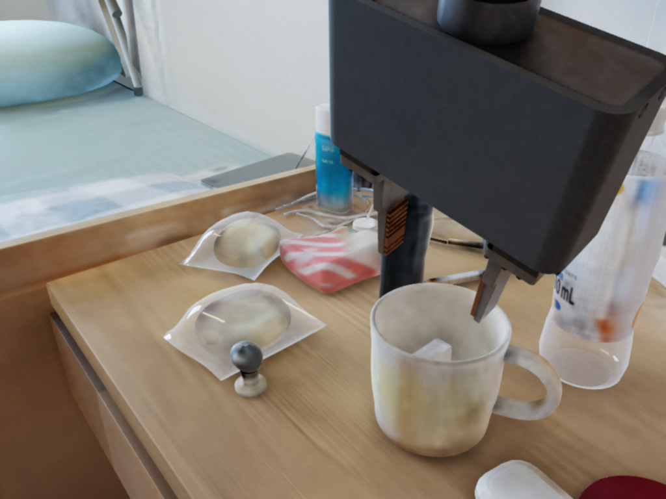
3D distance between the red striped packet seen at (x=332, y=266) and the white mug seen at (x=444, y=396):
8.6in
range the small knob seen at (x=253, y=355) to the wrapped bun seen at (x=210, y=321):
2.0in
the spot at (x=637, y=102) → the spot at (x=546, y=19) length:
2.2in
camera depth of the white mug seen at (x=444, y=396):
13.5in
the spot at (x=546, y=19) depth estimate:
8.9in
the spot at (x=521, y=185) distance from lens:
9.0in
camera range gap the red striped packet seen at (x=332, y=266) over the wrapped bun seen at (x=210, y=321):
3.6in
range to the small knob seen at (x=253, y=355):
16.4in
